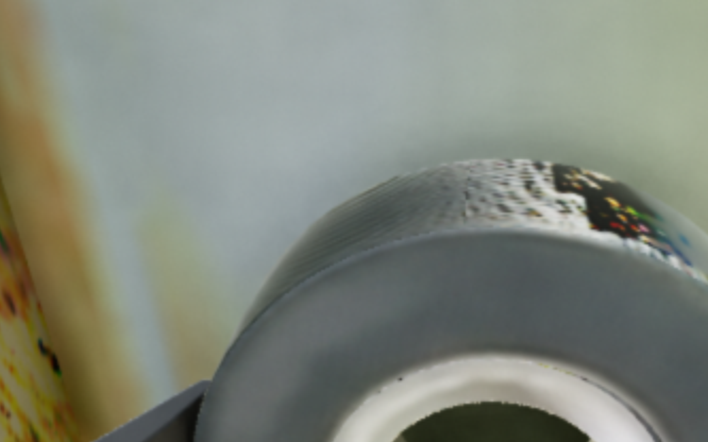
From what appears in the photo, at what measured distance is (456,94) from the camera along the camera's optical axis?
0.368 feet

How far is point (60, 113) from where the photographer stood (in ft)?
0.408

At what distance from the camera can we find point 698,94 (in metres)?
0.106

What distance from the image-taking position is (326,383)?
0.099 m

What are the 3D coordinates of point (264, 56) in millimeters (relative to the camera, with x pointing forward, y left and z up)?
(115, 12, 23)

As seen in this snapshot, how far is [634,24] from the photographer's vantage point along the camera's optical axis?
0.103 m

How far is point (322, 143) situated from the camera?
0.392ft

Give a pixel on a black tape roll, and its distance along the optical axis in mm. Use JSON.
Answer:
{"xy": [532, 253], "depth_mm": 87}

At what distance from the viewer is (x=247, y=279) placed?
0.437ft

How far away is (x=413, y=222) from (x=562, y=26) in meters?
0.037

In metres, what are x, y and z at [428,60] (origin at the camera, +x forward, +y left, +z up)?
(0.111, -0.010, 0.022)

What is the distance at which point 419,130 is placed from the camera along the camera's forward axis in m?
0.116
